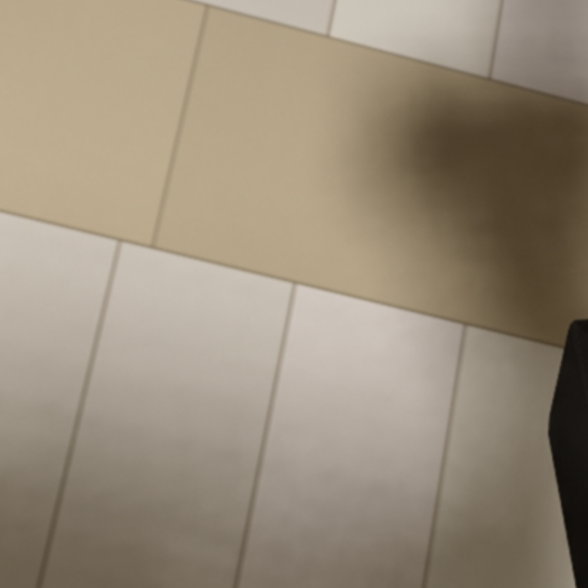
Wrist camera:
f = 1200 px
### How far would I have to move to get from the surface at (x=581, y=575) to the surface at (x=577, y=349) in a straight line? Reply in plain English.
Roughly 21 millimetres in a straight line.

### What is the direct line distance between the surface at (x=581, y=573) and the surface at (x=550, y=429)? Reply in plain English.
16 millimetres or so.

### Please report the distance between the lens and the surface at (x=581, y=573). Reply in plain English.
I'd say 113 millimetres.

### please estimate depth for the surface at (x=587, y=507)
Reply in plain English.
Maybe 111 millimetres.

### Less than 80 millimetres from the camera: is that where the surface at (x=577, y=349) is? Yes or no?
no

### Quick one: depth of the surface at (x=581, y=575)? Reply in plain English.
113 millimetres from the camera.

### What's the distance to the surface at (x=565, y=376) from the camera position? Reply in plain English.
117 millimetres, roughly.

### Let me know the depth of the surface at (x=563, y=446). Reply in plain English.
Looks like 118 millimetres.

